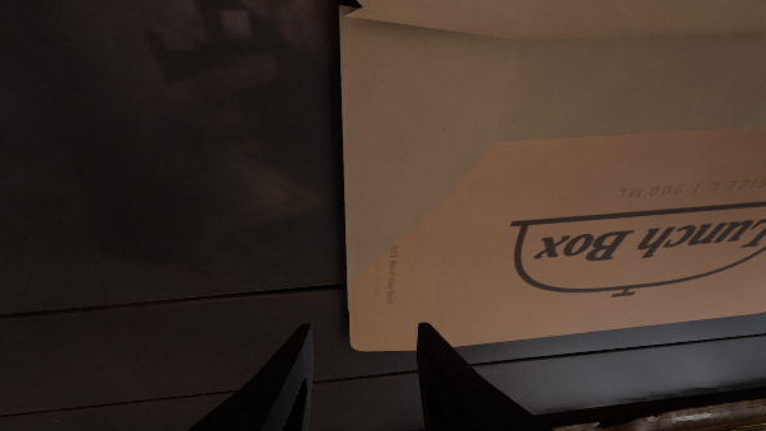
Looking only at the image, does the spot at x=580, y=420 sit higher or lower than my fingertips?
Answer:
lower
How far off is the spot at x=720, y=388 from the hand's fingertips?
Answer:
35.8 centimetres
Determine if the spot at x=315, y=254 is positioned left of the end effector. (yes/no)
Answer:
yes
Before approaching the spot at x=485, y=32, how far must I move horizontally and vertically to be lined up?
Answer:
3.1 centimetres to the right, 8.6 centimetres up
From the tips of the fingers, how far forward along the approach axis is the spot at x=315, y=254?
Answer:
3.8 centimetres
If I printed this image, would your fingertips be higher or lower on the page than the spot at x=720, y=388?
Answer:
higher
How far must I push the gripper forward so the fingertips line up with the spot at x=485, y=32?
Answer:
1.9 centimetres
